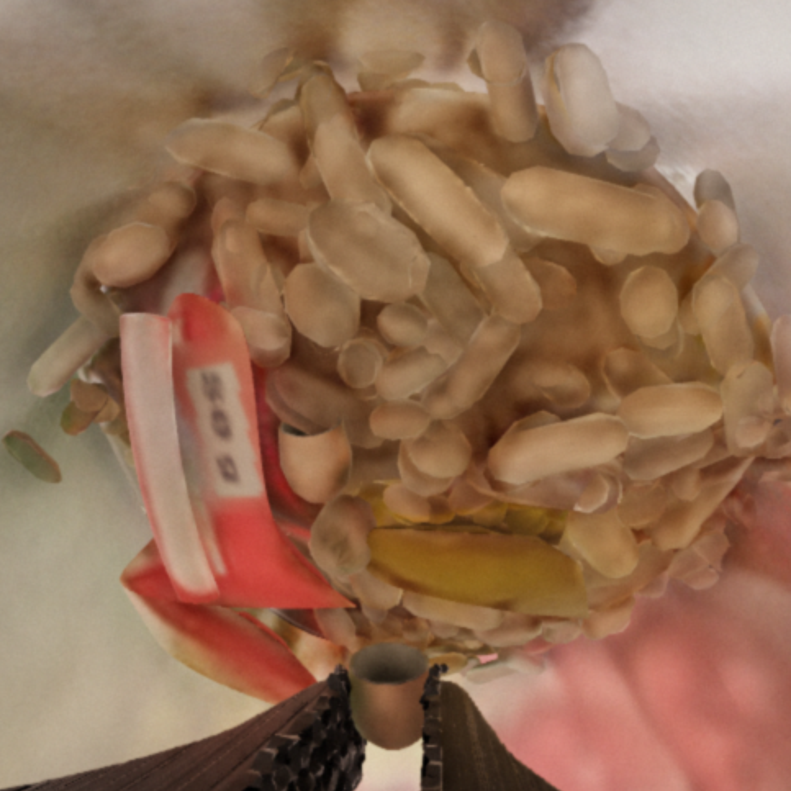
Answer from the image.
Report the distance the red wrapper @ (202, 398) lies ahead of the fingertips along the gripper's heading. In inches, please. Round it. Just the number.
1
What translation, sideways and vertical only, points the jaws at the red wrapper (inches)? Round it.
2 left; 2 up
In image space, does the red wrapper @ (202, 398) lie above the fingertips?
yes
